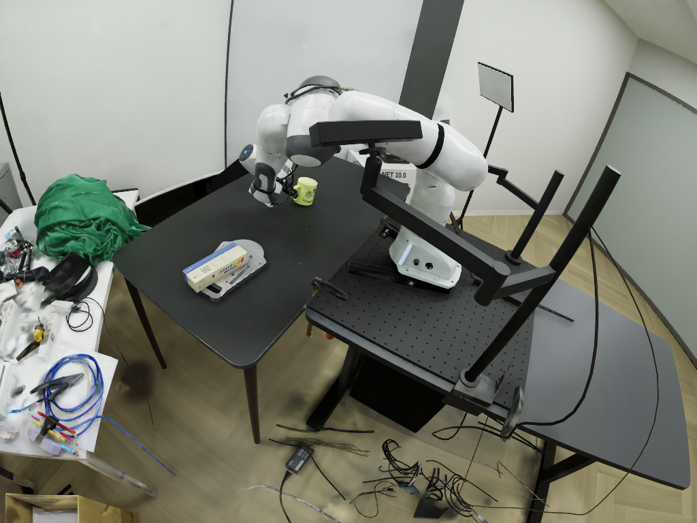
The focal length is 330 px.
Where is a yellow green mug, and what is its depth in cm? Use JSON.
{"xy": [303, 186], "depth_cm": 130.5}
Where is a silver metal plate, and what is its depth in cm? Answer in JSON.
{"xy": [254, 263], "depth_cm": 103.7}
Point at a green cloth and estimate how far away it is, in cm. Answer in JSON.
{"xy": [90, 208], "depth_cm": 91.7}
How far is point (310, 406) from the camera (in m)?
1.477
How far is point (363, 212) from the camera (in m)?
1.411
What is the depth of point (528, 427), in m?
0.632
